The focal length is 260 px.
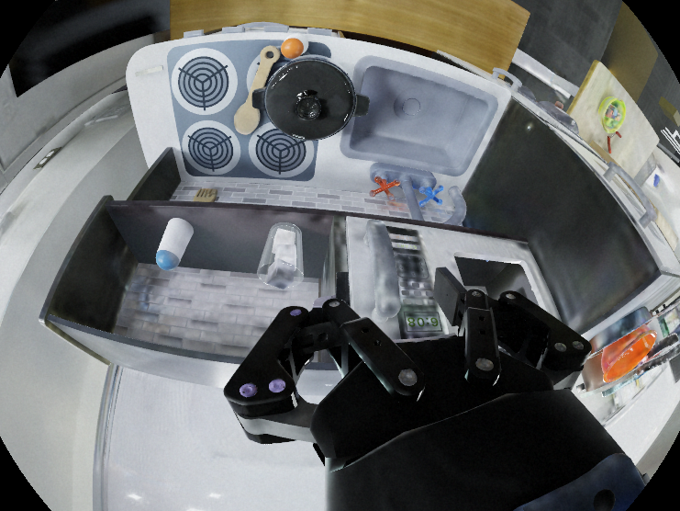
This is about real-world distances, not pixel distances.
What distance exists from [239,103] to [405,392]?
17.29 inches

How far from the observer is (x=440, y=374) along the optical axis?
0.250 feet

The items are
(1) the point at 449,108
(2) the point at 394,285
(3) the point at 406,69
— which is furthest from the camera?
(1) the point at 449,108

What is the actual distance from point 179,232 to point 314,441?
271 millimetres

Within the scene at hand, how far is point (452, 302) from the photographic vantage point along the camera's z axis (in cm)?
13.5

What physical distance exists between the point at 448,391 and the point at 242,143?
0.464 metres

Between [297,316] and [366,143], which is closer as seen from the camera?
[297,316]

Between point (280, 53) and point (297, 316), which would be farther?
point (280, 53)

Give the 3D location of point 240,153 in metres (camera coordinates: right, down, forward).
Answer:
(-0.177, -0.184, 0.426)

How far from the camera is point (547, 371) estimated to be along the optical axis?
0.072 m

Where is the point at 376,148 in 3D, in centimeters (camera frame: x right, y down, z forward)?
(6.7, -19.5, 45.2)

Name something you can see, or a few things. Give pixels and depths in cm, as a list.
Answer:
- clear container (291,253): 25.6 cm
- sink basin (442,120): 44.9 cm
- black lid (303,84): 27.5 cm

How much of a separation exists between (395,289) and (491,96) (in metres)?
0.389

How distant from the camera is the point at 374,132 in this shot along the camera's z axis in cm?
47.6

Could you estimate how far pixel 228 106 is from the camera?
352 mm

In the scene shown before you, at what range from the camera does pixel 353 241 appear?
0.257 meters

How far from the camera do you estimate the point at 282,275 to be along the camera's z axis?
0.823 ft

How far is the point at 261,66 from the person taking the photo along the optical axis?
300mm
